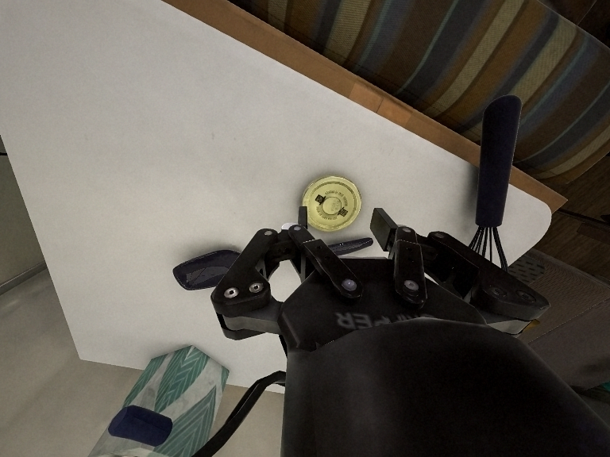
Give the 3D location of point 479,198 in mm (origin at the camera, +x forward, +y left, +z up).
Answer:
(195, -185, 32)

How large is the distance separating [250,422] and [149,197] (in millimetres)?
694

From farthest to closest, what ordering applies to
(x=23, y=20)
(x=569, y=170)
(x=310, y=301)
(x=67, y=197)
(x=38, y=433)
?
(x=38, y=433) > (x=569, y=170) > (x=67, y=197) > (x=23, y=20) > (x=310, y=301)

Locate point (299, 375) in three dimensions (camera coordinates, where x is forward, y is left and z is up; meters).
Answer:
(0.049, 0.002, -0.040)

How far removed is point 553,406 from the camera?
0.030 meters

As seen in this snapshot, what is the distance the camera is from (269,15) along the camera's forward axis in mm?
185

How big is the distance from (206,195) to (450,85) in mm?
297

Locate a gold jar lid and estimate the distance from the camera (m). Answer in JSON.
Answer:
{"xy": [330, 197], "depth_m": 0.197}

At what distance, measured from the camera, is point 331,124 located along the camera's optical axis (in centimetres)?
17.3

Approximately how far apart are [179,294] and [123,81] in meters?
0.265

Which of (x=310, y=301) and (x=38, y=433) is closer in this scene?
(x=310, y=301)

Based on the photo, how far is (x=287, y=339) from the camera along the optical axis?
6.6 cm

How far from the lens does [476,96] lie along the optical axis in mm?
207

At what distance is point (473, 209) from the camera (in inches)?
8.53

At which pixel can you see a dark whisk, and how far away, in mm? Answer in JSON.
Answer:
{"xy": [496, 186], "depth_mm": 179}

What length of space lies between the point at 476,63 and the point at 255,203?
0.277 metres

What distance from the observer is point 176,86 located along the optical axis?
0.158 meters

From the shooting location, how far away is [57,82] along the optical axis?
157 millimetres

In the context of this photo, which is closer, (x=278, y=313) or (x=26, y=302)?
(x=278, y=313)
